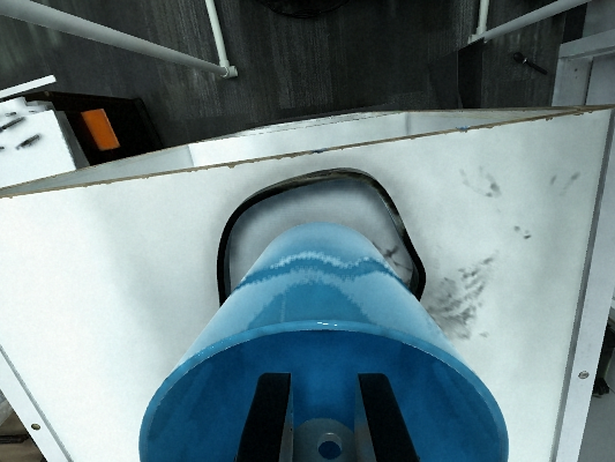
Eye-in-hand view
The camera's distance to pixel (455,9) comes out to 1.3 meters.
In this image, the depth of pixel (130,141) is roughly 1.3 meters.
Of pixel (373,390) and pixel (545,89), the shallower in depth is pixel (373,390).
The camera depth at pixel (340,8) is 1.3 meters.
In the real scene, pixel (545,89) and pixel (499,51) are separated by 0.3 meters, point to point.
Pixel (88,74) has a depth from the camera of 1.4 meters.
Along the camera's viewing axis, pixel (499,51) is 1.3 meters out.
